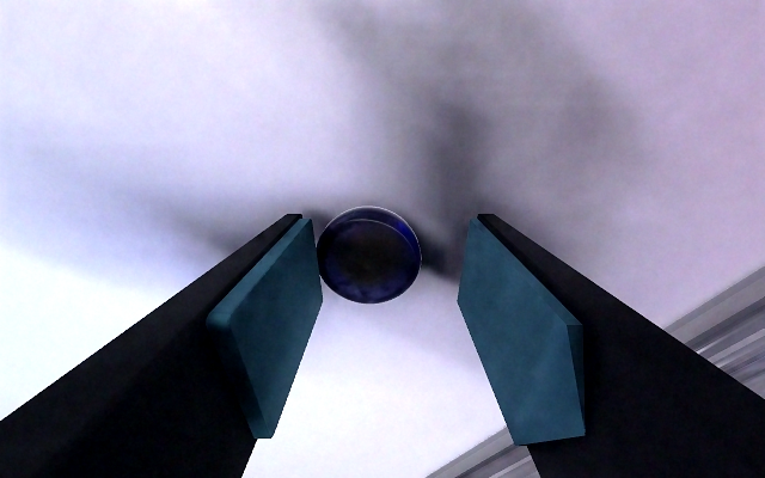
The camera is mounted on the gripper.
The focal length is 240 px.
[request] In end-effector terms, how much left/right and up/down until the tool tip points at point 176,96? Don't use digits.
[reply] fifty-five millimetres to the left, forty-four millimetres up
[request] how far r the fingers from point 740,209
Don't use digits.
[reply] one hundred six millimetres
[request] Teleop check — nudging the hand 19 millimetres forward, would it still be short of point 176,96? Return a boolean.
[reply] false
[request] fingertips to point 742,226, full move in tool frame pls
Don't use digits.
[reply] one hundred nine millimetres to the right, nine millimetres up, nine millimetres forward
